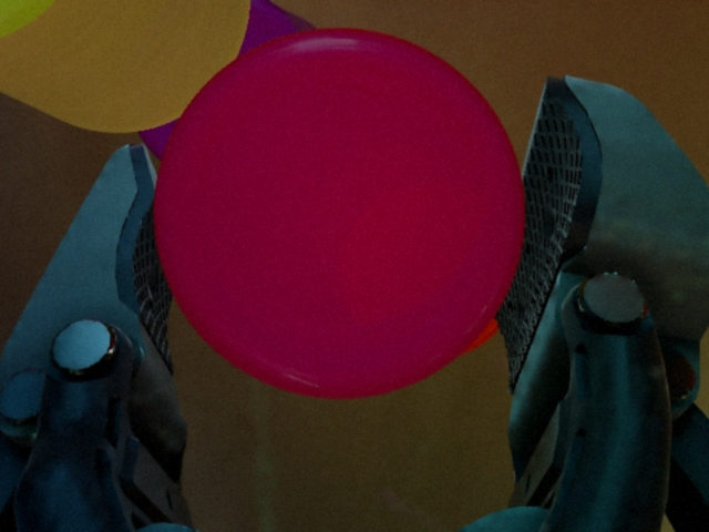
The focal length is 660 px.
In this picture, how far from the camera is the pinkish-red plastic cup at pixel [334, 163], in inches? Round it. Tell me briefly. -> 4 inches from the camera.
Along the viewing direction, how far away is the point at [127, 169], in inches? Round it. Answer in a sentence. -> I'd say 4 inches.
Looking at this photo, would you say the point at [134, 438] is nearer to the camera than the point at [393, 440]? -> Yep.
Determine whether the point at [546, 450] or the point at [61, 268] is closer to the camera. Tell me briefly. -> The point at [546, 450], I think.
Tell me the distance from the viewpoint to the point at [562, 417]. Answer in inches. Round it. Tell me briefly. -> 3 inches, roughly.
Taking 6.6 inches as the threshold, is the point at [291, 530] beyond it from the camera? -> Yep.
If you stretched a string from the point at [562, 417] straight to the pinkish-red plastic cup at pixel [334, 163], how long would it be, in inches? Round it. Tell me briefly. -> 2 inches
